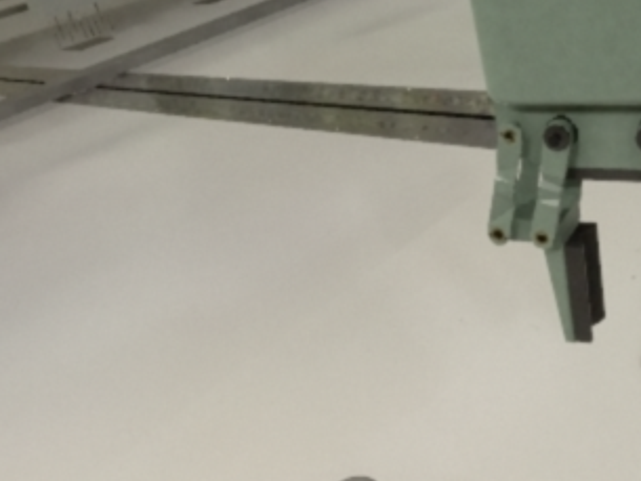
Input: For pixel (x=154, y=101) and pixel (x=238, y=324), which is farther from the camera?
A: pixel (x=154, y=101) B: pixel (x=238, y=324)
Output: A
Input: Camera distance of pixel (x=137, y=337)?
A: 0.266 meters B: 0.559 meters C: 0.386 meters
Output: B
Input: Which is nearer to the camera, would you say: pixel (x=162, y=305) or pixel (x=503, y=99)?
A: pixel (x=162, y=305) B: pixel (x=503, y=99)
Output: B
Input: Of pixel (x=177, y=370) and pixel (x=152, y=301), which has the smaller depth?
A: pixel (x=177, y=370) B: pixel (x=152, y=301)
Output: A
